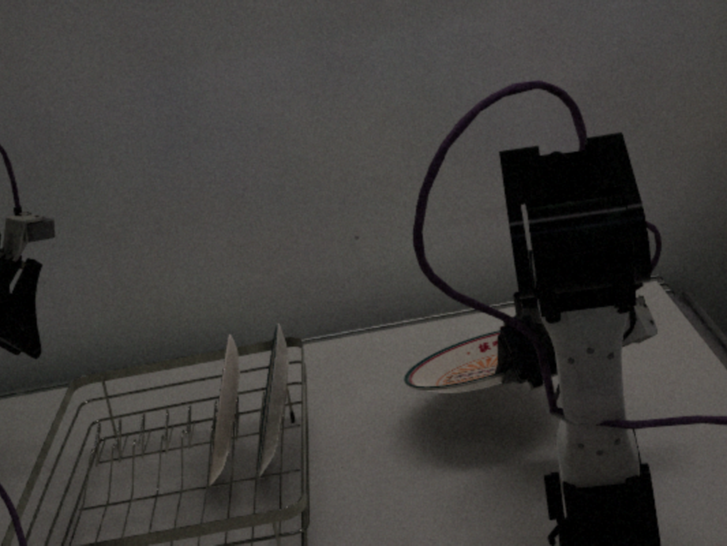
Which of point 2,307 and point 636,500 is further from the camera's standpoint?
point 2,307

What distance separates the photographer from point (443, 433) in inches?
52.99

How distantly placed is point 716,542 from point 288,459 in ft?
1.735

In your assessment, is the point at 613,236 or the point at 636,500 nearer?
the point at 613,236

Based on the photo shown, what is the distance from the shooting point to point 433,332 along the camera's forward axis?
1622mm

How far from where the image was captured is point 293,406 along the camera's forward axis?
1.483 meters

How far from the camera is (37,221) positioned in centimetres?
135.6

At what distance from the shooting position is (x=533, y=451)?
4.175 feet

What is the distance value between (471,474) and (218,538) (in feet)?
0.970

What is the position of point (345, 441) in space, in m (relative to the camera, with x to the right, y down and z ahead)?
(-0.022, 0.213, 1.370)

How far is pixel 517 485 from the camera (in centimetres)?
121.4

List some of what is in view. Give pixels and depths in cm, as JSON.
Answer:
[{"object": "teal rimmed plate", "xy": [457, 369], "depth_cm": 137.0}, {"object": "white plate", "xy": [274, 418], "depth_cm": 122.0}, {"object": "silver wire dish rack", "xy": [253, 520], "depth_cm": 104.6}]

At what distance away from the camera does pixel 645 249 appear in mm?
724

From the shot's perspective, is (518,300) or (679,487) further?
(679,487)

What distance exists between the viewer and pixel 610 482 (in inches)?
34.55

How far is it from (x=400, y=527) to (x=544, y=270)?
529 mm

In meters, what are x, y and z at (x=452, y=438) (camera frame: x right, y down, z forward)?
(0.109, 0.203, 1.331)

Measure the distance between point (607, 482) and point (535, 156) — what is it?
27.8 cm
